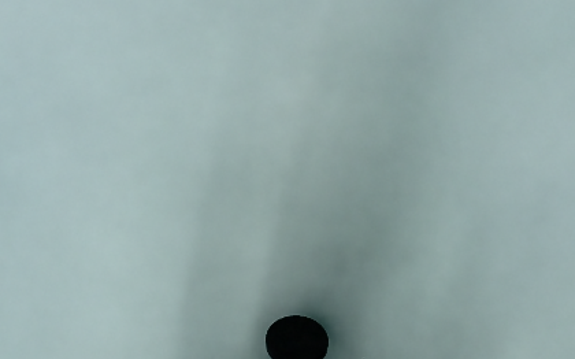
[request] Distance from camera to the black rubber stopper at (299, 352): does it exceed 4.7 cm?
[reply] Yes
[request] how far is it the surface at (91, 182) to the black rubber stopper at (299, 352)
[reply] ~8.4 cm
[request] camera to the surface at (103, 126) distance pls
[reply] ~11.4 cm
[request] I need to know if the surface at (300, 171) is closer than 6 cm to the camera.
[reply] No
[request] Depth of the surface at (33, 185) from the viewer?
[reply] ~11.5 cm
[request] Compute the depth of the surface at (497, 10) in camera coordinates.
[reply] ~10.5 cm
